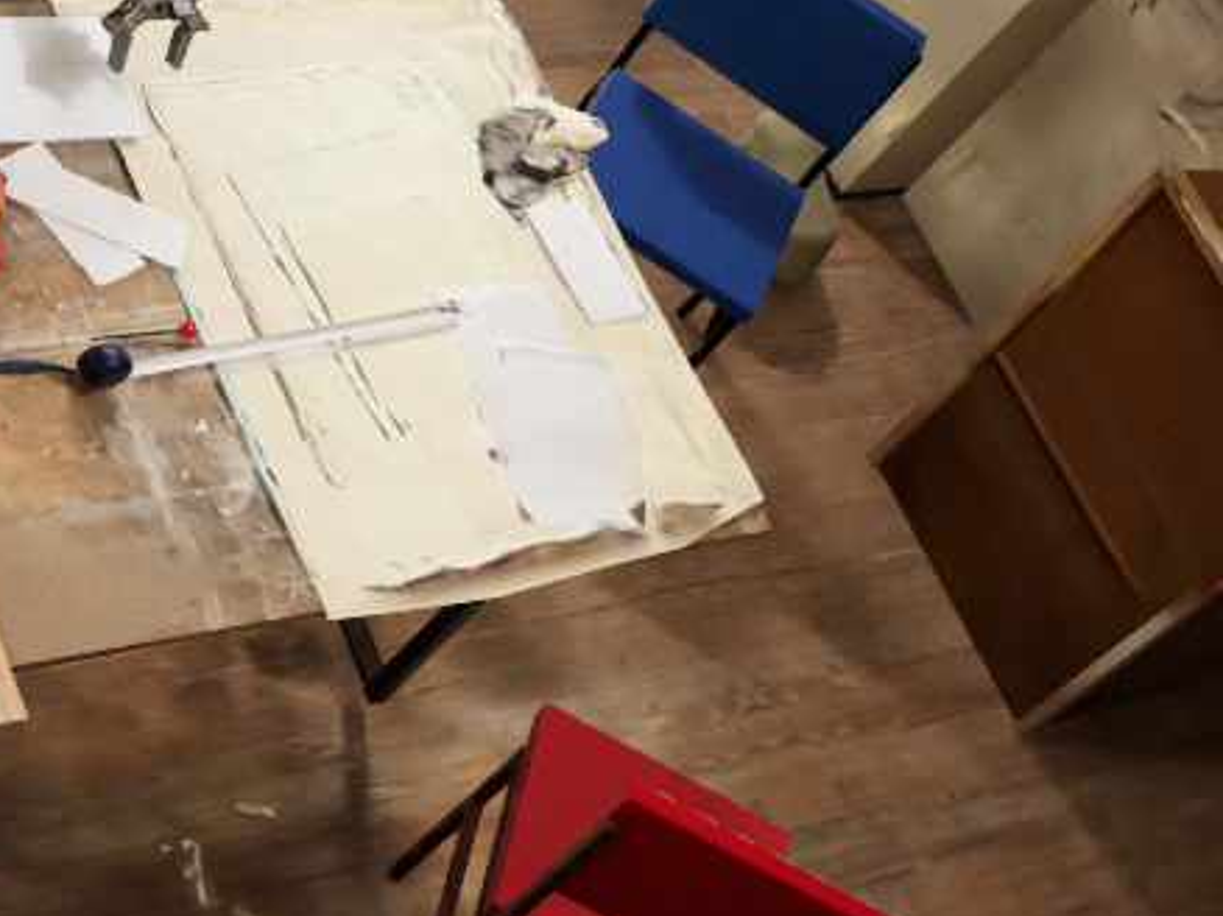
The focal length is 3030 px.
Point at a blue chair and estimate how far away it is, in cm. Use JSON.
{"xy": [755, 4], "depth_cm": 479.1}
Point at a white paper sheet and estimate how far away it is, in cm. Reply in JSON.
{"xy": [582, 445], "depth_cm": 400.4}
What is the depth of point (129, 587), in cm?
355.6
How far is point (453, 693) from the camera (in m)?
4.596
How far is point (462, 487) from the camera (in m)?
3.875
